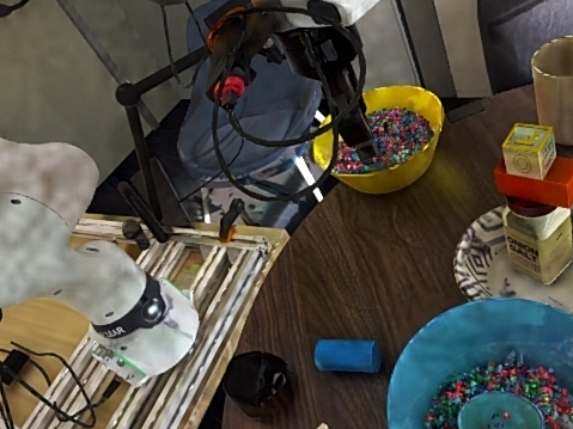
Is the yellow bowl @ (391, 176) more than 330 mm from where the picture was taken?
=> Yep.
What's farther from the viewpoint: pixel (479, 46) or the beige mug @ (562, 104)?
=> pixel (479, 46)
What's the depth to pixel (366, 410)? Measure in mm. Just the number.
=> 485
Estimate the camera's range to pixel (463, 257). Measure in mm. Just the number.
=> 498
